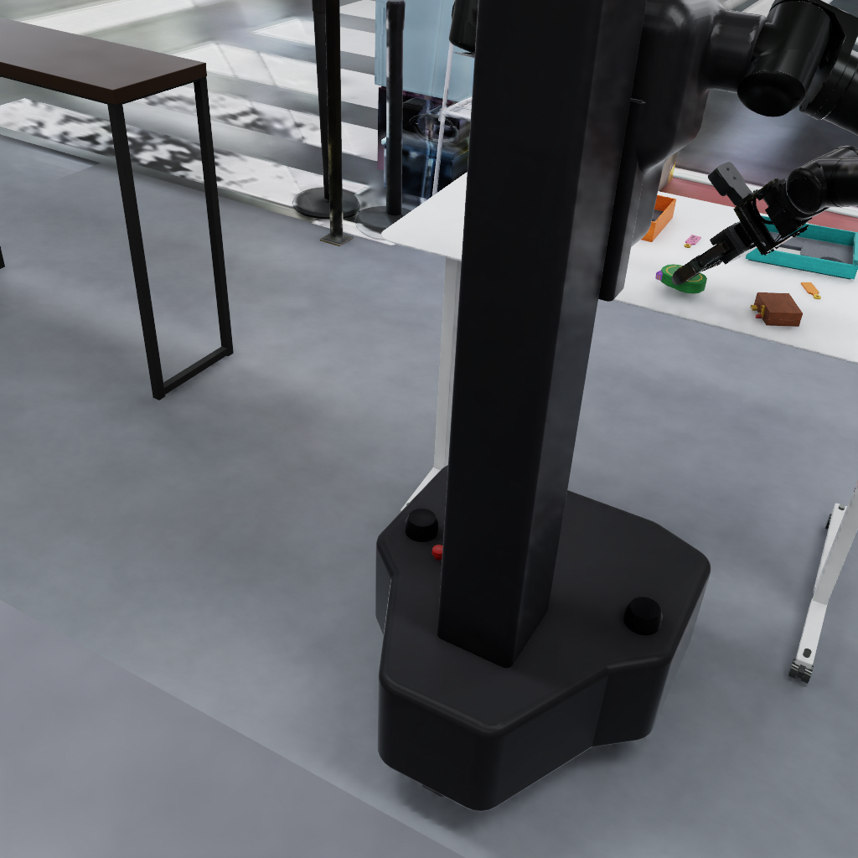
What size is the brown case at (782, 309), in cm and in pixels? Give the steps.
Real size ≈ 9.0 cm
Edge pixels: (750, 308), (800, 310)
Size in pixels = √((800 − 750)² + (310 − 308)²) = 50 px
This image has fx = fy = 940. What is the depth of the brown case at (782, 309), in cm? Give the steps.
Depth = focal length × real size / size in pixels = 940 × 9.0 / 50 = 169.2 cm
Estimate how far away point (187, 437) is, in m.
2.685
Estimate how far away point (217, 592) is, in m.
2.192
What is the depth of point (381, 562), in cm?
187.7
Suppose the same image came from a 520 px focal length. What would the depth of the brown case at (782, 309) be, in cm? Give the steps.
Depth = focal length × real size / size in pixels = 520 × 9.0 / 50 = 93.6 cm
